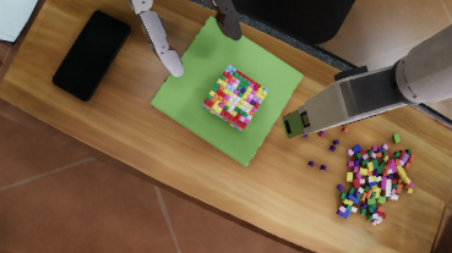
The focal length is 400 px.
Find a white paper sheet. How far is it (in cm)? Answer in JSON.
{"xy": [6, 14], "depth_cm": 75.2}
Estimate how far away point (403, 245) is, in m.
0.641
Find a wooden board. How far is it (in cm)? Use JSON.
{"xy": [115, 104], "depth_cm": 70.7}
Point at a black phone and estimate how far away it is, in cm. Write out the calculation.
Location: (80, 83)
Opposite edges: (68, 92), (114, 17)
Size in the image = sqrt((114 - 68)^2 + (92 - 17)^2) = 88 px
Real size: about 16.3 cm
Depth = focal length * real size / size in the image = 400 * 16.3 / 88 = 74.1 cm
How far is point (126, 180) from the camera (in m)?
1.161
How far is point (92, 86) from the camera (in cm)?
70.4
